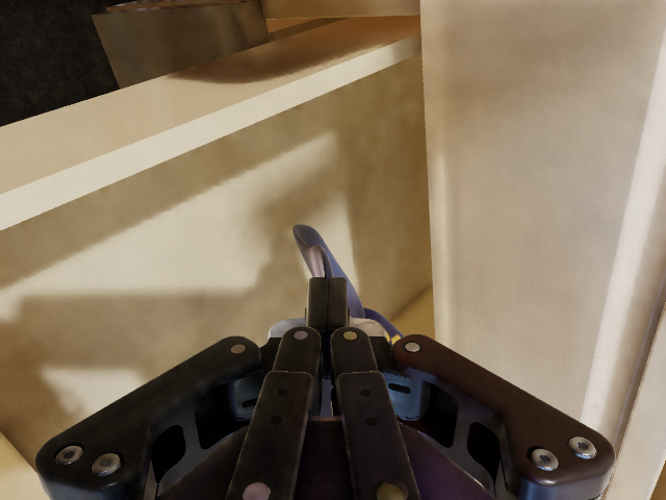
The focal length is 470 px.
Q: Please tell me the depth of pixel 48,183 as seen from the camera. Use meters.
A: approximately 0.161 m
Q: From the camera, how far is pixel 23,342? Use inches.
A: approximately 10.5 in
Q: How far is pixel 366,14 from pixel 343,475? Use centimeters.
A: approximately 25.4 cm
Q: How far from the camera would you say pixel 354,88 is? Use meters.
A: approximately 0.389 m
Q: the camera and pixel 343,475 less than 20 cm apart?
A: yes
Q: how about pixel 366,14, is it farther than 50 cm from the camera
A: no
